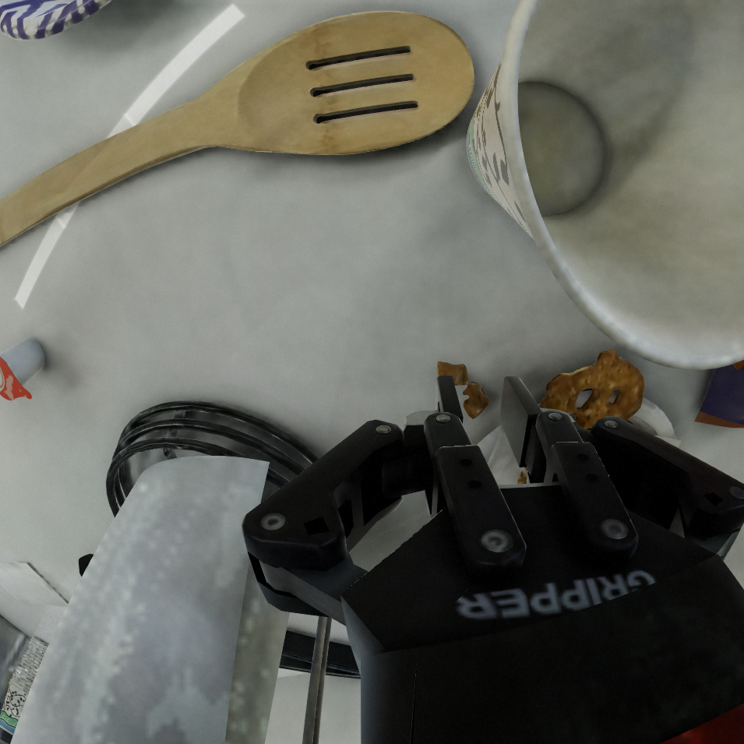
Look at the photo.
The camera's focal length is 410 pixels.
Estimate the sideways and vertical offset of the paper cup at (609, 144) from the gripper's line of sight.
Answer: right by 5.4 cm; up by 11.1 cm
Estimate the sideways and vertical offset of the pretzel at (604, 386) from the gripper's line of sight.
Answer: right by 6.7 cm; up by 0.0 cm
Estimate the sideways and vertical offset of the spot at (293, 219) from the gripper's line of sight.
Answer: left by 7.8 cm; up by 7.4 cm
Estimate the sideways and vertical offset of the spot at (318, 181) from the gripper's line of sight.
Answer: left by 6.7 cm; up by 8.9 cm
Estimate the sideways and vertical offset of the spot at (110, 199) from the gripper's line of sight.
Answer: left by 17.4 cm; up by 9.5 cm
